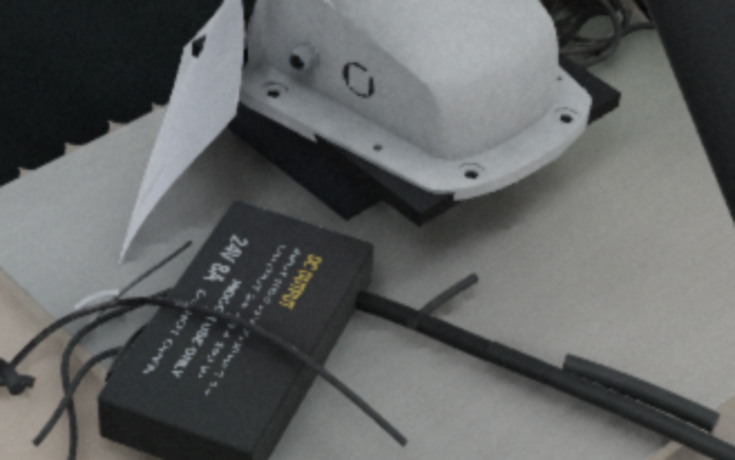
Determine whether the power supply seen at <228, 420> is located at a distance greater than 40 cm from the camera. yes
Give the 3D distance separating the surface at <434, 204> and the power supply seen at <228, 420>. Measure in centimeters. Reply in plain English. Looks like 17.7 cm.
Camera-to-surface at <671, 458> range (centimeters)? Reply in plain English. Depth: 99.9 cm.
